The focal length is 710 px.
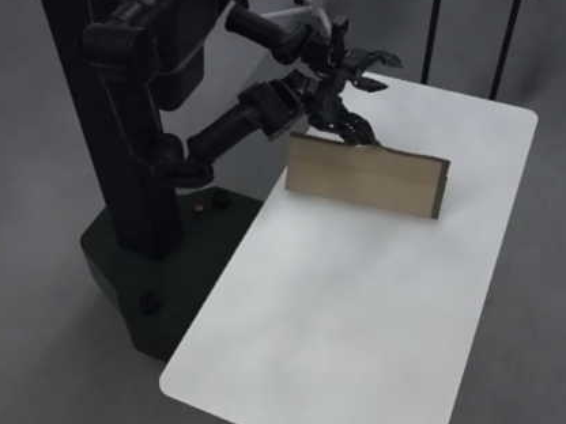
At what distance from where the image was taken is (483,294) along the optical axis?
1.650m

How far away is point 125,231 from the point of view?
7.478 feet

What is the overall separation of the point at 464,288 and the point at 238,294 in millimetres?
525

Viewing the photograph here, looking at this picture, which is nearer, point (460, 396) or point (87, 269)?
point (460, 396)

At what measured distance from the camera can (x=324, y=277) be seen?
1.693 meters

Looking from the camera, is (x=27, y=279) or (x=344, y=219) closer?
(x=344, y=219)

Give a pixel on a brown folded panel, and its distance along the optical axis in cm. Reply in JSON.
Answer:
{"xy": [335, 170], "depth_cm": 181.3}

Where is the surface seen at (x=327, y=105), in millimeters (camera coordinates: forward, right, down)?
(1654, 103, -249)

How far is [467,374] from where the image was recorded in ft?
7.857

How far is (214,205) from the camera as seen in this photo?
2.462 meters

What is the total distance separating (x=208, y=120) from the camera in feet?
10.719

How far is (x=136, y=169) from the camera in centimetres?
200.0

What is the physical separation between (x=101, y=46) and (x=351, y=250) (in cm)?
75.9

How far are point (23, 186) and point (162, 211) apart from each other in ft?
3.562

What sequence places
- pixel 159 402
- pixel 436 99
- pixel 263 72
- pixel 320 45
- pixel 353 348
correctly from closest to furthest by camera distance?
pixel 353 348, pixel 320 45, pixel 436 99, pixel 159 402, pixel 263 72

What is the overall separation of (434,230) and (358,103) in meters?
0.515

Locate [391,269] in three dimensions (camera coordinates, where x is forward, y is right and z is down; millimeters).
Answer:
(1703, 258, 138)

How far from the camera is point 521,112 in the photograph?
2.061 meters
